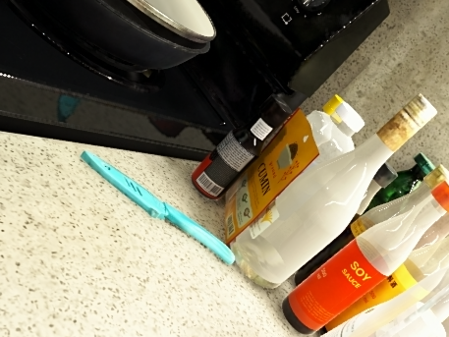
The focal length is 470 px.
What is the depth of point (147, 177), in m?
0.57
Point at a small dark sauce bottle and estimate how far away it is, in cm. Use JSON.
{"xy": [250, 140], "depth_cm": 59.8}
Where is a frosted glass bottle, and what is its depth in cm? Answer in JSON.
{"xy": [322, 191], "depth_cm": 52.7}
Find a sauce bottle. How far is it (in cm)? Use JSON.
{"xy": [381, 245], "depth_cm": 52.1}
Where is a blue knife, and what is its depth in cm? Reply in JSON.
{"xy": [128, 184], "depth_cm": 51.5}
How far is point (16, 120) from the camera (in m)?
0.45
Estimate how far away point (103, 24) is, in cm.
50.2
